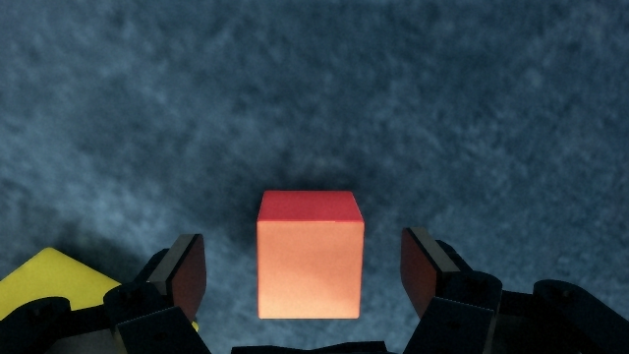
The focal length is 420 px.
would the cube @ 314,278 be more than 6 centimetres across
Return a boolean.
False
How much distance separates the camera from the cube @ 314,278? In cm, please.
14.8 centimetres.
